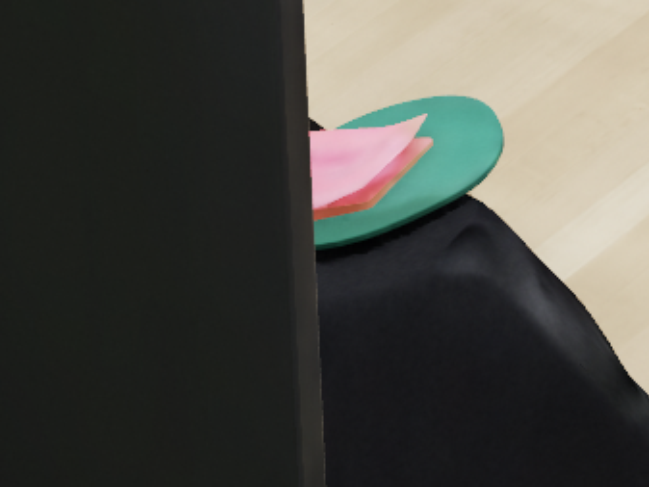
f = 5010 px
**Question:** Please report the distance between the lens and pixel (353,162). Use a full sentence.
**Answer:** The camera sees pixel (353,162) at a depth of 7.5 feet.

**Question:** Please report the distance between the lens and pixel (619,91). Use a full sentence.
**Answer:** The camera sees pixel (619,91) at a depth of 8.4 feet.

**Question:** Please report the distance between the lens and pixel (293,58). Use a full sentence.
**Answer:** The camera sees pixel (293,58) at a depth of 4.7 feet.

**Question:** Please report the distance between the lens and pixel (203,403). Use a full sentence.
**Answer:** The camera sees pixel (203,403) at a depth of 4.9 feet.

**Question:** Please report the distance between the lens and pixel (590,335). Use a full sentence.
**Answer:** The camera sees pixel (590,335) at a depth of 7.2 feet.

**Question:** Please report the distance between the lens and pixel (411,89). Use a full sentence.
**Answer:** The camera sees pixel (411,89) at a depth of 8.4 feet.

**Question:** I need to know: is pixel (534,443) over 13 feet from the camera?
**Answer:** no

